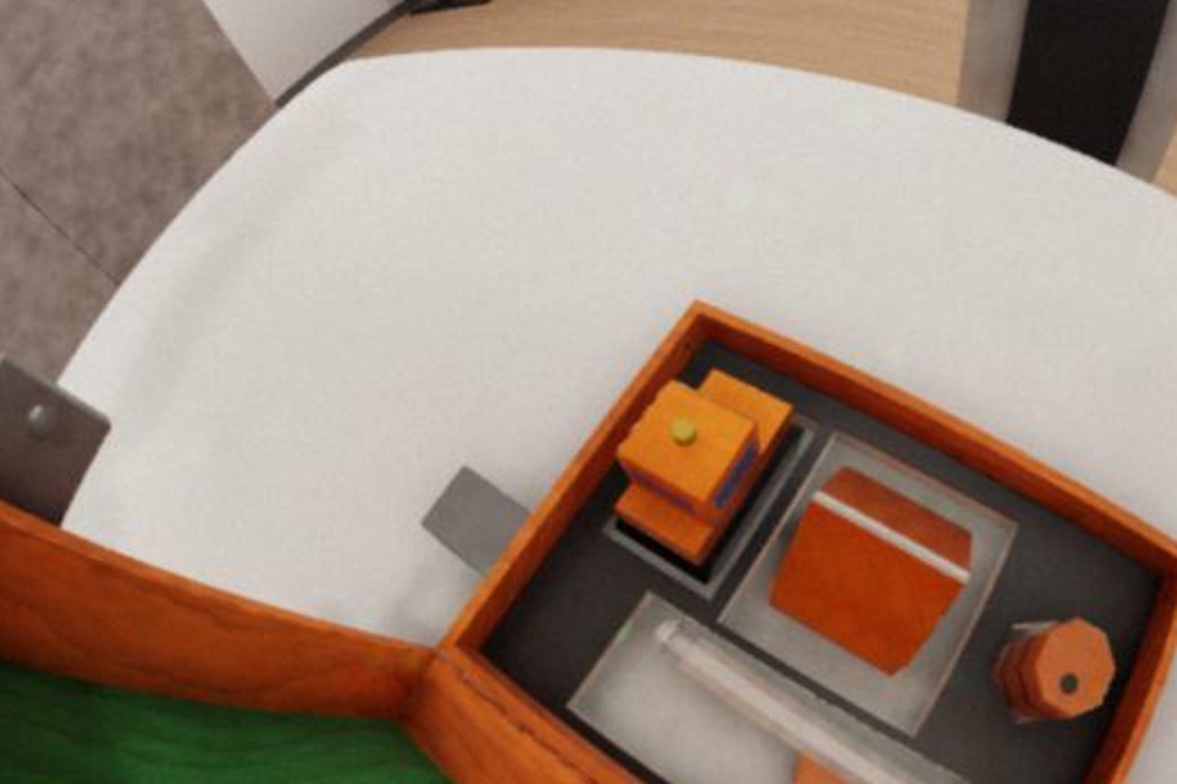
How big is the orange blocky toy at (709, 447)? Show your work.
Real size: about 3.7 cm
Opposite edges: (644, 549), (749, 385)
Size in the image = sqrt((749 - 644)^2 + (549 - 385)^2) = 195 px
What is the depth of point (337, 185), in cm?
22.7
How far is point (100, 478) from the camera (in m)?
0.187
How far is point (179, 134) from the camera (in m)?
0.621
